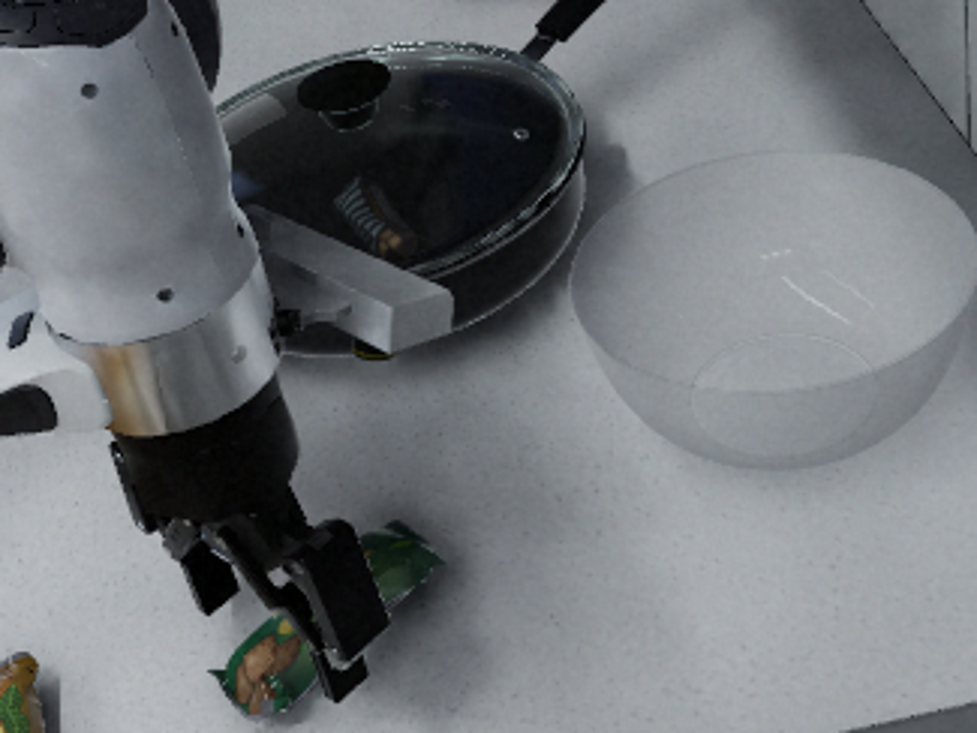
the translucent white bowl @ 786,250 width (real) = 199 mm
the black frying pan @ 494,277 → the translucent white bowl @ 786,250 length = 164 mm
distance camera to the translucent white bowl @ 786,250 = 923 mm
